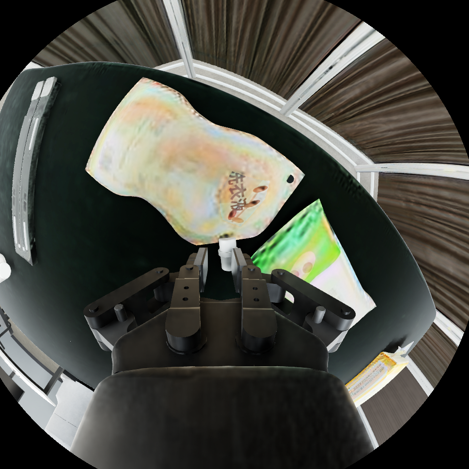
Distance, please: fingertips to point (97, 78). (in centimeters) Roughly is fine. Leave out the unit.
26

Distance, please: fingertips to the folded laptop stand at (29, 173). (in centimeters) Roughly is fine. Leave out the unit.
28

Distance, please: fingertips to point (346, 200). (in centimeters) Roughly is fine. Leave out the unit.
15

